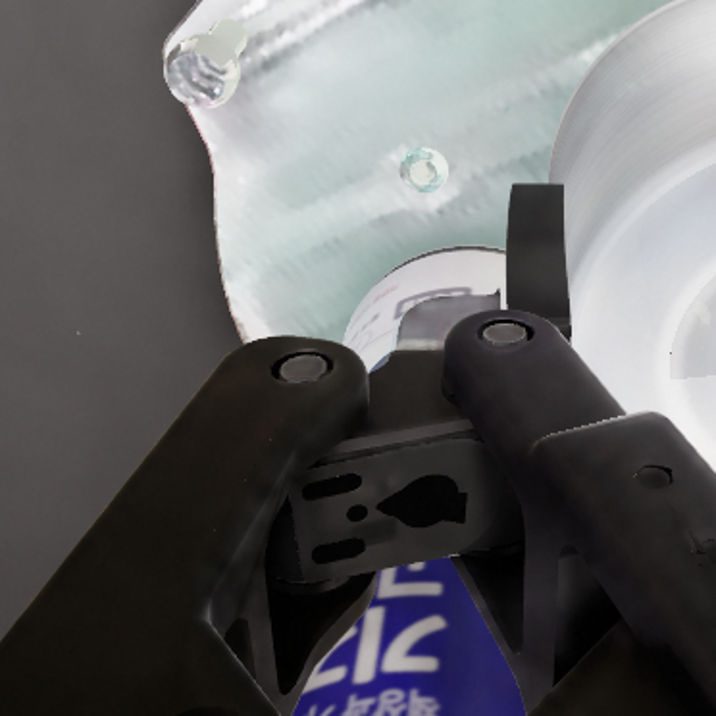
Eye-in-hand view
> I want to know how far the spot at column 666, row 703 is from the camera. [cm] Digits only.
8.6
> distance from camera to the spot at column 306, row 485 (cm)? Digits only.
11.9
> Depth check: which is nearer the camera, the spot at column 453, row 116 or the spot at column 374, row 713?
spot at column 374, row 713
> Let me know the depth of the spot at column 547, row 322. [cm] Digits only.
12.4
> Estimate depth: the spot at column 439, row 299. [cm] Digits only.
14.1
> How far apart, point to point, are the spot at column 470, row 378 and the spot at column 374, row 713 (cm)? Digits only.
7.0
